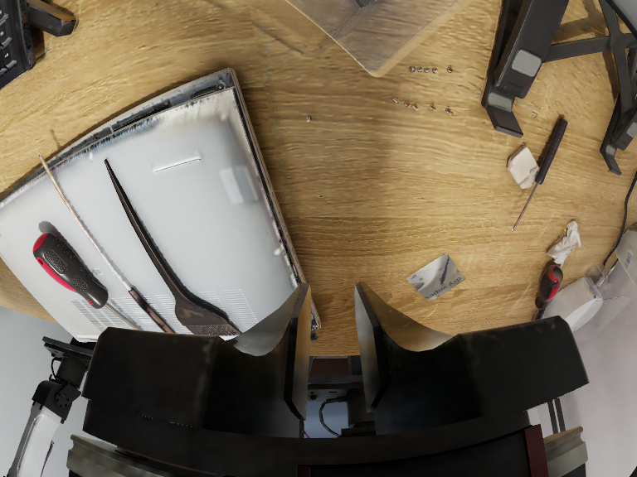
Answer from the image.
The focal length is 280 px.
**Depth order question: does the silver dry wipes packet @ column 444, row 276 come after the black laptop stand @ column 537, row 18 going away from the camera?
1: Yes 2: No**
1

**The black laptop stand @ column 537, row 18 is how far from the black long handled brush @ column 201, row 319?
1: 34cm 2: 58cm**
1

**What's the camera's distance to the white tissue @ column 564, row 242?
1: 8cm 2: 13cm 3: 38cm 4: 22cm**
4

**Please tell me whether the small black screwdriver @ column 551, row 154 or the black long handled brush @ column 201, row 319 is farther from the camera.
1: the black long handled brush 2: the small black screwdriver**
1

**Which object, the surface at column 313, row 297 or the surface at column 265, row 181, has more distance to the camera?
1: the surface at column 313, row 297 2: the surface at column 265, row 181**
1

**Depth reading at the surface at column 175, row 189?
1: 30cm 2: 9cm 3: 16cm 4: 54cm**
3

